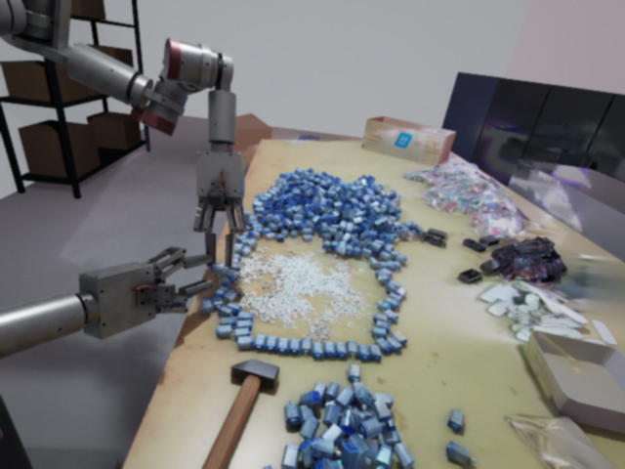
Check whether pixel (579, 325) lies at a greater depth than the hammer @ (219, 456). Reply YES or NO. YES.
For my depth test, please say which of the motor @ (367, 428) and pixel (446, 396) is the farther object. pixel (446, 396)
Could you check which is nearer to the camera, pixel (507, 384) or pixel (590, 244)? pixel (507, 384)
Along the viewing direction, how far away is pixel (609, 233), in cm? 123.8
